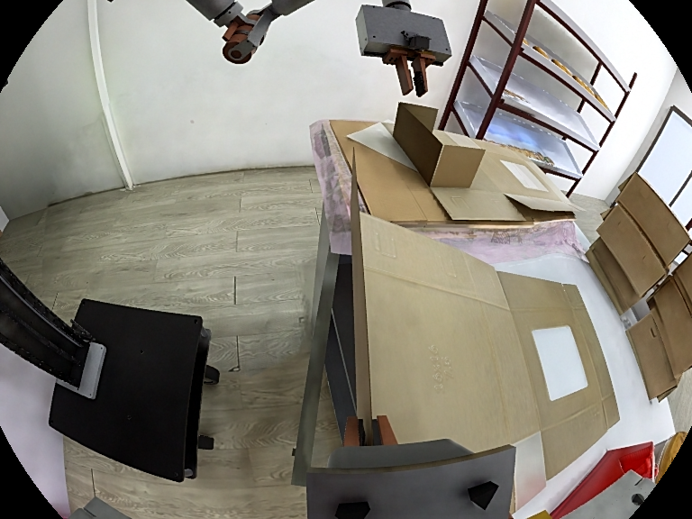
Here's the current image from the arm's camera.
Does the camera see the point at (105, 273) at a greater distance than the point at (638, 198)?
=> yes
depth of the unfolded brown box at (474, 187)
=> 38.7 cm
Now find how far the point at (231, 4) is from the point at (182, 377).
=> 85.8 cm
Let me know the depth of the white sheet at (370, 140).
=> 43.3 cm
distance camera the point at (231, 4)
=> 30.6 cm
